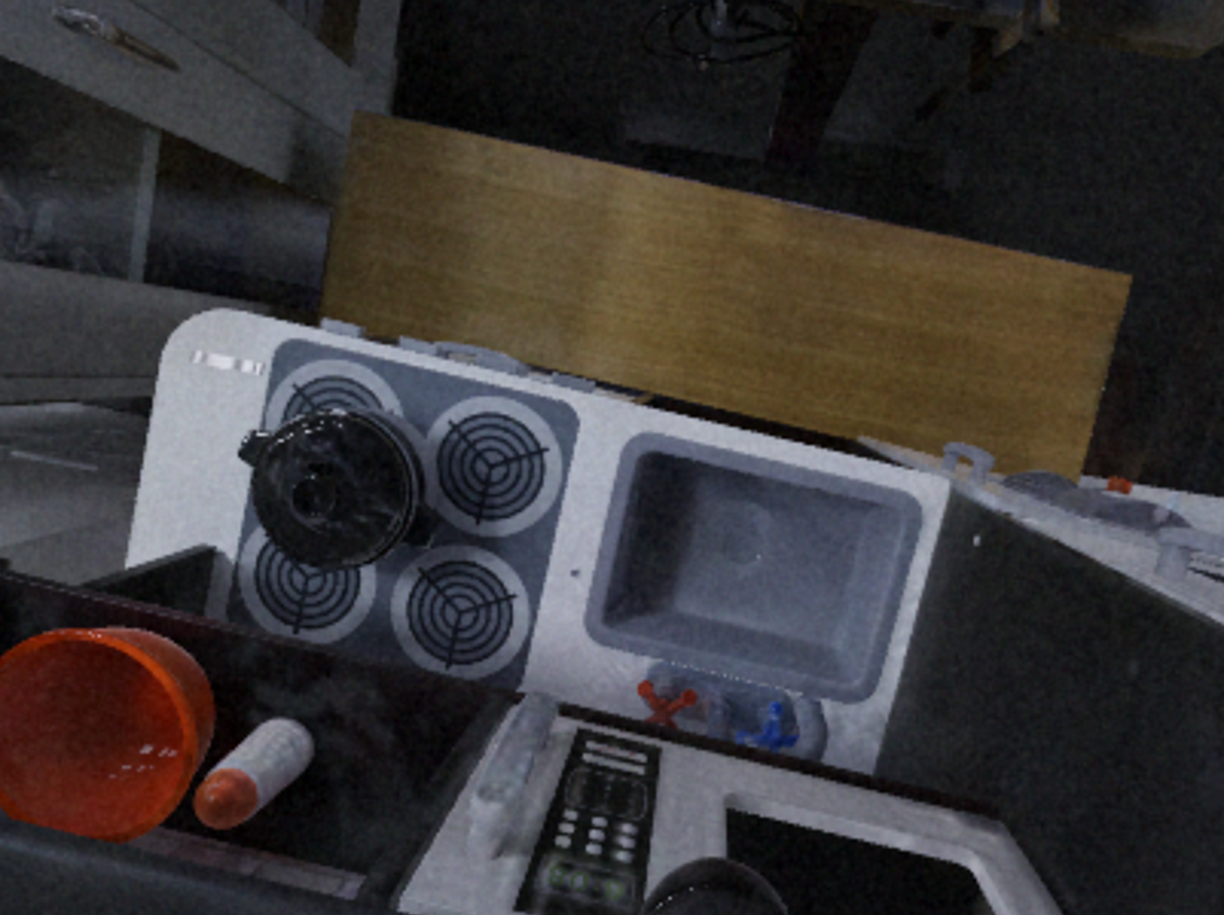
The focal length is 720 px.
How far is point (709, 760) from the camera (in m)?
0.388
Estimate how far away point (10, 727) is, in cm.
36.3
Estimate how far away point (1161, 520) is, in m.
0.569
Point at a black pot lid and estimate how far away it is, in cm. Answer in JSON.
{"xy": [364, 480], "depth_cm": 52.4}
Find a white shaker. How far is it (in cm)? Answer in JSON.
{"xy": [257, 770], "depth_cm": 36.1}
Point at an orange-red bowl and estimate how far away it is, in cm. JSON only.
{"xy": [105, 699], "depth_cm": 39.3}
